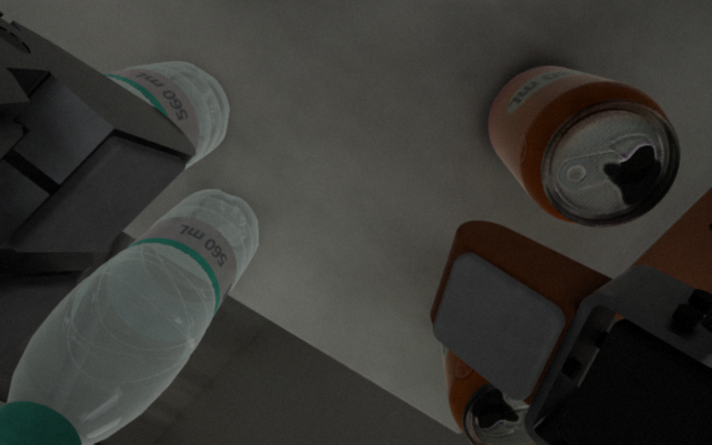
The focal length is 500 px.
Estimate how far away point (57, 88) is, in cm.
7.6
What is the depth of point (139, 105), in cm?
9.9
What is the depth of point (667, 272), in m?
0.78
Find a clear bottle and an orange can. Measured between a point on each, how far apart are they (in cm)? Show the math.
Clear bottle: at (120, 311), depth ≈ 20.4 cm
Orange can: at (617, 143), depth ≈ 21.0 cm
Difference across the image ≈ 21.8 cm
Depth difference = 21.0 - 20.4 = 0.6 cm
Total distance = √(difference across the image² + depth difference²) = √(21.8² + 0.6²) = 21.8 cm
